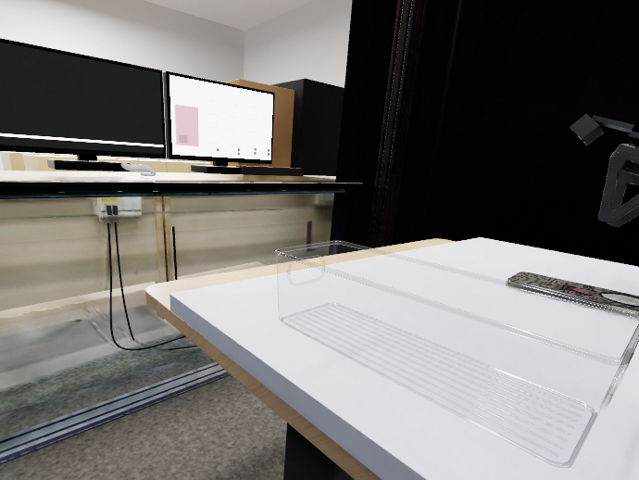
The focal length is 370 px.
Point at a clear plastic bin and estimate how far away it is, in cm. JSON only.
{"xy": [370, 305], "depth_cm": 27.5}
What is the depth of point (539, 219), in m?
1.467
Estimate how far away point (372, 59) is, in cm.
159.9
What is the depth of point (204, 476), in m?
0.880
